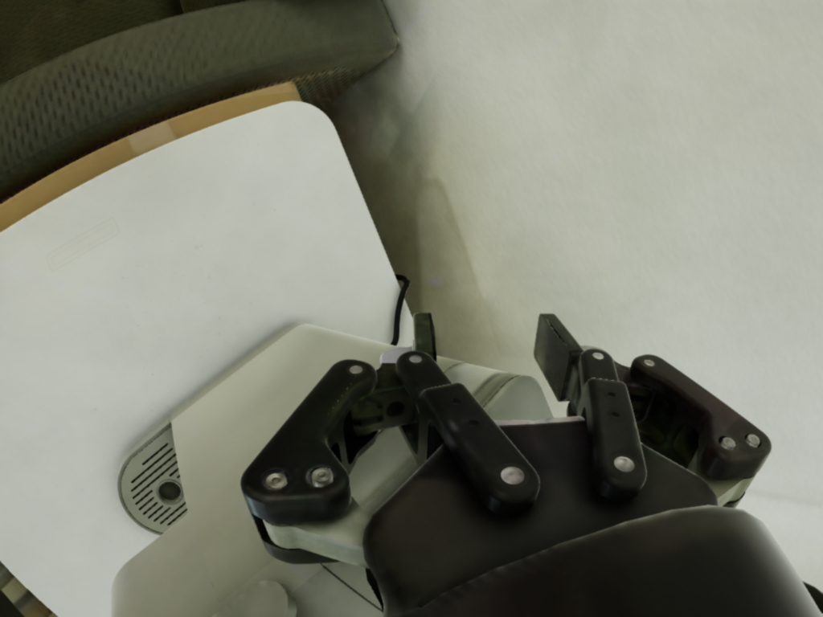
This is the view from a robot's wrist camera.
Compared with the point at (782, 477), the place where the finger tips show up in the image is higher.
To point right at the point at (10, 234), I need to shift 15.6 inches to the left and 1.9 inches up.
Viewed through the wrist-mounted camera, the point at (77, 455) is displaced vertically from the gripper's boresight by 6.4 inches down.
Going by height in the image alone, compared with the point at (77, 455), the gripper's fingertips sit higher.
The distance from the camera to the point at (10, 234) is 8.9 inches.
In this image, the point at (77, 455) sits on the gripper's left.
